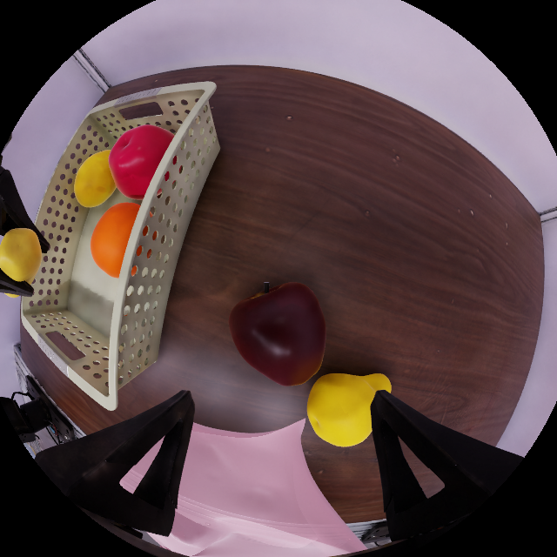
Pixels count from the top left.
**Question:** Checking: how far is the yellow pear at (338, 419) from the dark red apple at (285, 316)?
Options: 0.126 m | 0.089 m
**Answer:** 0.089 m

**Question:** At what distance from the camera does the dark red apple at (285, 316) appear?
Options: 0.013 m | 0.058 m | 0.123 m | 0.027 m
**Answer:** 0.123 m

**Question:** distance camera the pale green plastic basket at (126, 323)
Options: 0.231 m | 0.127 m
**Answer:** 0.127 m

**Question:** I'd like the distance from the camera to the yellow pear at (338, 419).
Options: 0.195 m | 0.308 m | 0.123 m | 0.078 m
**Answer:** 0.123 m

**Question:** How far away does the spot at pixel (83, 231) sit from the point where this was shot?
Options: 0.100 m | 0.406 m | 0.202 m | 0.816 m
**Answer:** 0.202 m

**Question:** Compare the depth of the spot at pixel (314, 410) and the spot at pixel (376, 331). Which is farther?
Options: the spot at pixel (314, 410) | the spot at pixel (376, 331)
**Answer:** the spot at pixel (376, 331)

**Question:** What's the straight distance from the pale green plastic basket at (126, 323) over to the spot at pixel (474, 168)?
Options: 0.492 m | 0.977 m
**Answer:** 0.492 m

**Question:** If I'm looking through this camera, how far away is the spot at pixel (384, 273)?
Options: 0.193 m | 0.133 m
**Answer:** 0.193 m

